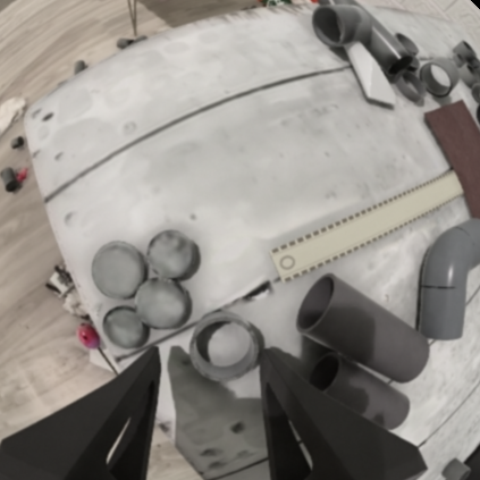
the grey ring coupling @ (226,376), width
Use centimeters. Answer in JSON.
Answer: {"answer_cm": 2.9}
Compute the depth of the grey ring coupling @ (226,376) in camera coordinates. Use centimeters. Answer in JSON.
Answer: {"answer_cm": 10.4}
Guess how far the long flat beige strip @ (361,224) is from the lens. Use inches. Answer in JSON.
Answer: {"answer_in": 4.5}
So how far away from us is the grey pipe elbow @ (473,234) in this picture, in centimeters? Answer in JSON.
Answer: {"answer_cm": 9.0}
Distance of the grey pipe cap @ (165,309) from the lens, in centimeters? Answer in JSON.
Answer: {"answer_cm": 11.0}
